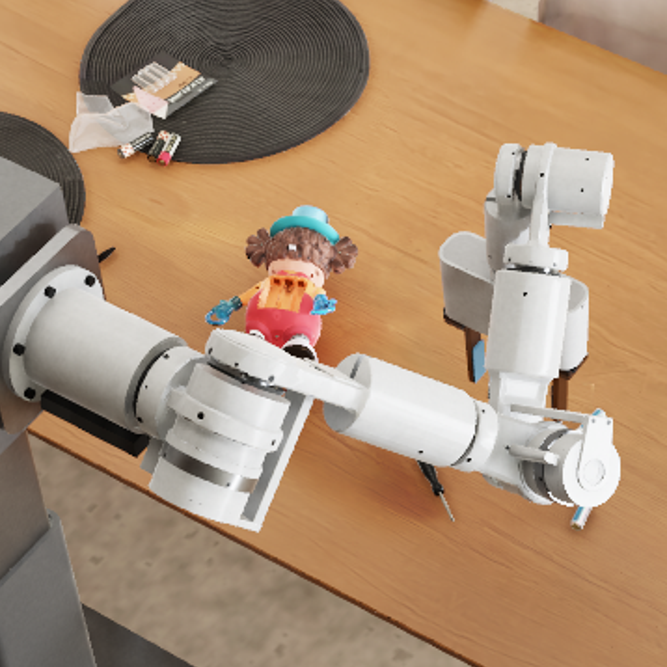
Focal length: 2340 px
the clear plastic bag at pixel [92, 118] range from camera	3.1 metres
the battery blister pack at pixel [157, 92] range from camera	3.1 metres
the black round placemat at pixel [287, 40] depth	3.2 metres
excess range of point [40, 578] relative to point [574, 449]	0.4 metres
est. distance the black round placemat at pixel [287, 40] to point [271, 328]	0.6 metres
depth to point [513, 408]	2.2 metres
measured depth of point [543, 272]	2.2 metres
